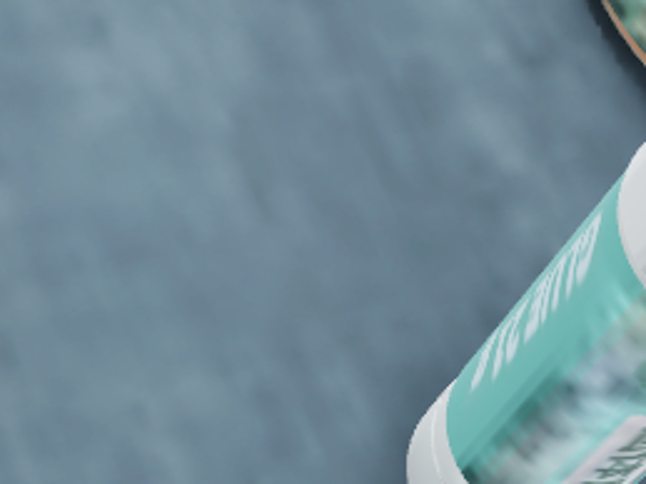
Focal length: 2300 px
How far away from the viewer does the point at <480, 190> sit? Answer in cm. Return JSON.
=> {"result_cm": 31.0}
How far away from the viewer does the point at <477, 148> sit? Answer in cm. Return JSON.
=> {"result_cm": 31.3}
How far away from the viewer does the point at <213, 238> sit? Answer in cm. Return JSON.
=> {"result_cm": 29.4}
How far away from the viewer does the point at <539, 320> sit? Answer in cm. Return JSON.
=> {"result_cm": 24.6}
